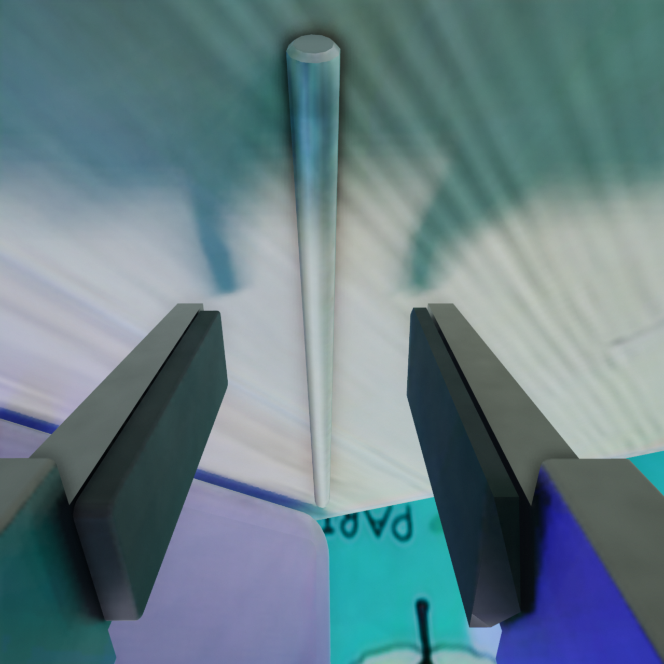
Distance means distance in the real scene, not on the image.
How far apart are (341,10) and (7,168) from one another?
0.055 meters

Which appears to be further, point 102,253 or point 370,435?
point 370,435

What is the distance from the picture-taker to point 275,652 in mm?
173

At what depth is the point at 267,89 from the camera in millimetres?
63

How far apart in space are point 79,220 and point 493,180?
0.225ft

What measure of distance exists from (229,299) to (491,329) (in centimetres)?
5.8

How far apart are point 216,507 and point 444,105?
0.525 feet

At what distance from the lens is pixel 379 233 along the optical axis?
8.3cm

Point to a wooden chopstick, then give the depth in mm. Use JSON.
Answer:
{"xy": [319, 238], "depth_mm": 76}

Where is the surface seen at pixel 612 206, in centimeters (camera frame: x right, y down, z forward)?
(4.7, -2.1, 7.9)

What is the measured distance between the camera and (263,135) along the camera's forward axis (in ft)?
0.223

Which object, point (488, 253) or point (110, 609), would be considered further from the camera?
point (488, 253)

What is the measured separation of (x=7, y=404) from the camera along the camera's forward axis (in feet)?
0.444

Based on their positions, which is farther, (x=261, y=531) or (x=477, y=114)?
(x=261, y=531)

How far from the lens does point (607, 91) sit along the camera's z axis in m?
0.063

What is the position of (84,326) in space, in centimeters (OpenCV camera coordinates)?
(-5.5, -0.1, 10.5)

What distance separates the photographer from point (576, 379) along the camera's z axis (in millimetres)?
126

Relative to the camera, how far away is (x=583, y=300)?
9.9 cm
